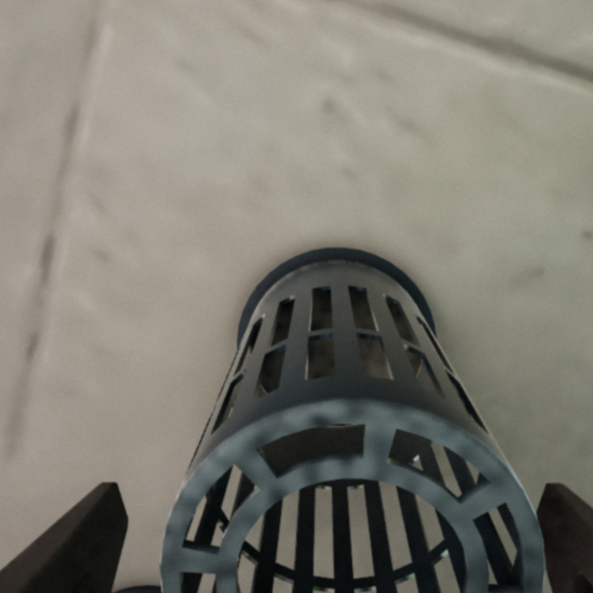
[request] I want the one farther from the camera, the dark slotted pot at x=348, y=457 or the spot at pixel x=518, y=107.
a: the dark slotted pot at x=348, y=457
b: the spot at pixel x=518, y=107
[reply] b
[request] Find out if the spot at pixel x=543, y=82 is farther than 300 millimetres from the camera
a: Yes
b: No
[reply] b
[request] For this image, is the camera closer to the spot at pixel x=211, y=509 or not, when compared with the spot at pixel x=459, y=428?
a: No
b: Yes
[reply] a
